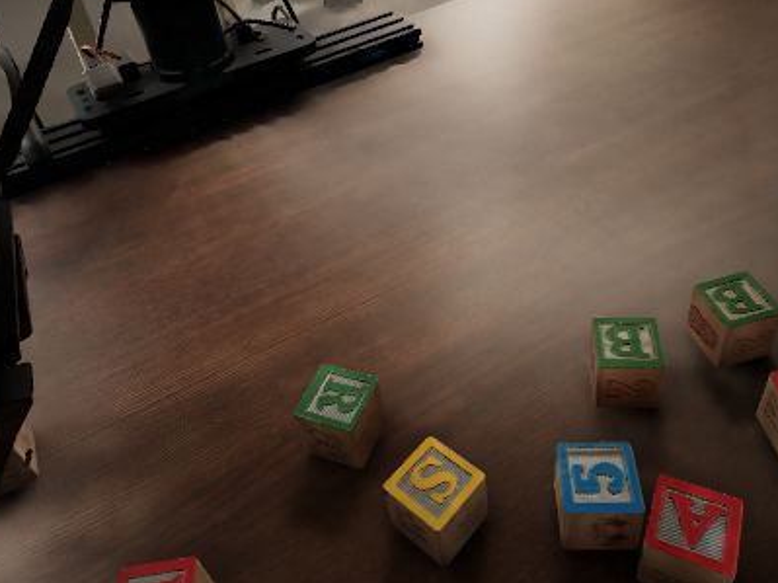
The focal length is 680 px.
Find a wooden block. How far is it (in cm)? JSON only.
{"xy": [439, 525], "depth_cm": 25.6}
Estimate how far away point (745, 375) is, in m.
0.326
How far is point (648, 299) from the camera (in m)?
0.370
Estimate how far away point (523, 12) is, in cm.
67.4
